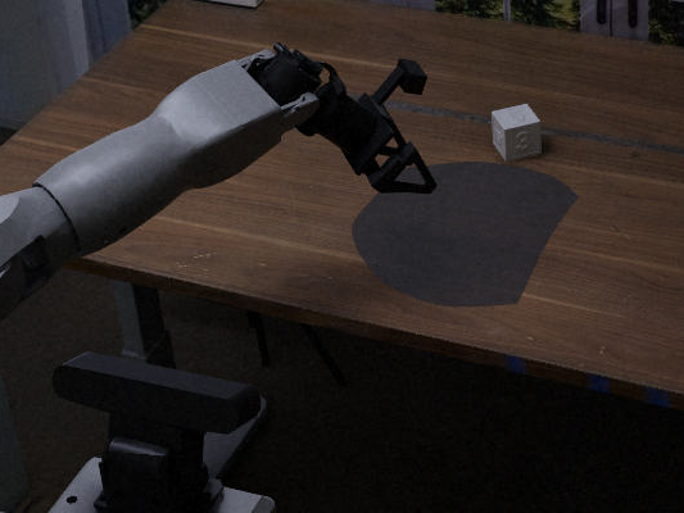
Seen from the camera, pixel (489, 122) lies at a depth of 8.4 feet.
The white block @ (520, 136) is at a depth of 8.0 feet.
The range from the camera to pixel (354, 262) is 7.6 feet.
